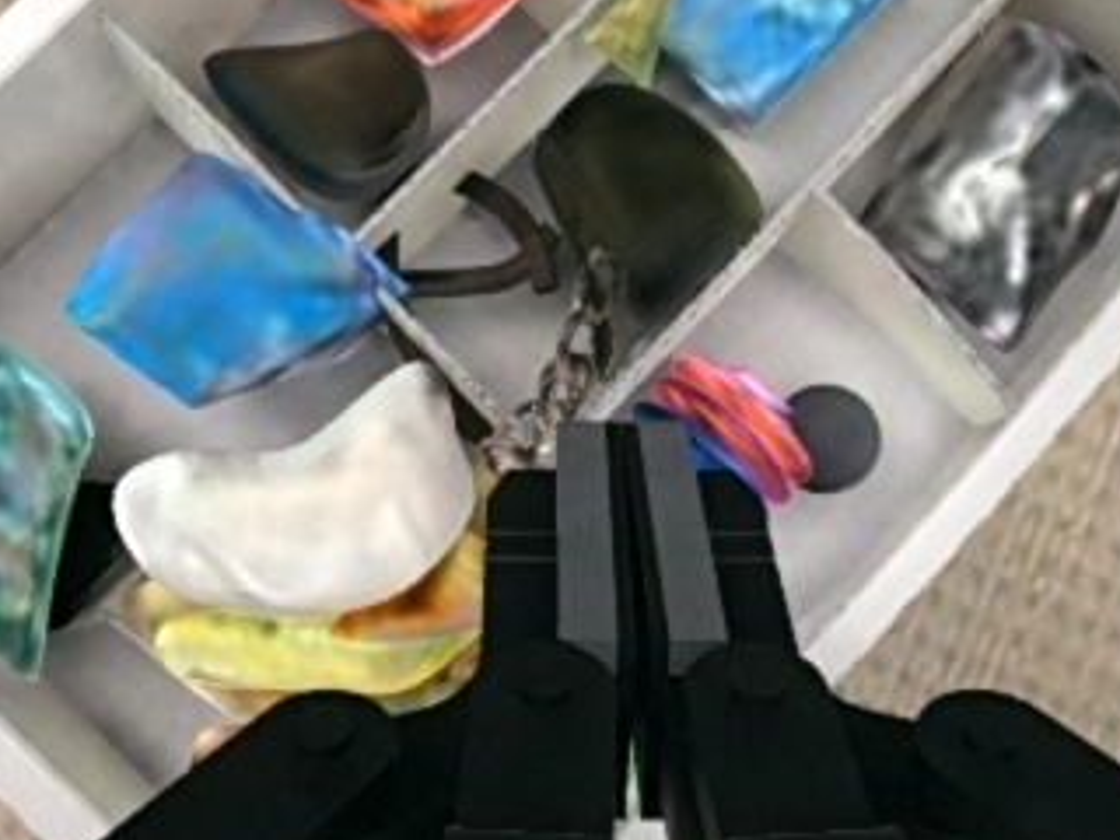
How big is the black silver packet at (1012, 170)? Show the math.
Real size ~ 4.7 cm
Edges: (925, 283), (1096, 63)
Apparent size = sqrt((1096 - 925)**2 + (283 - 63)**2) = 279 px
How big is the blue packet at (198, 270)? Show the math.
Real size ~ 3.7 cm
Edges: (126, 217), (328, 366)
Apparent size = sqrt((328 - 126)**2 + (366 - 217)**2) = 251 px
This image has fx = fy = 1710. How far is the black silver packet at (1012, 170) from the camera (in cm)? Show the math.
Distance from the camera = focal length * real size / apparent size = 1710 * 4.7 / 279 = 28.8 cm
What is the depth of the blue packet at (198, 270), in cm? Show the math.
Distance from the camera = focal length * real size / apparent size = 1710 * 3.7 / 251 = 25.2 cm
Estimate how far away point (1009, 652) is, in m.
0.47
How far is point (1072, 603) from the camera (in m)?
0.47
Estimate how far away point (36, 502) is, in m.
0.25
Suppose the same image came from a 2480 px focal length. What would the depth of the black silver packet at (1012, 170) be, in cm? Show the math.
Distance from the camera = focal length * real size / apparent size = 2480 * 4.7 / 279 = 41.8 cm
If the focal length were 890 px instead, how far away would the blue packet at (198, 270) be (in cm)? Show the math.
Distance from the camera = focal length * real size / apparent size = 890 * 3.7 / 251 = 13.1 cm
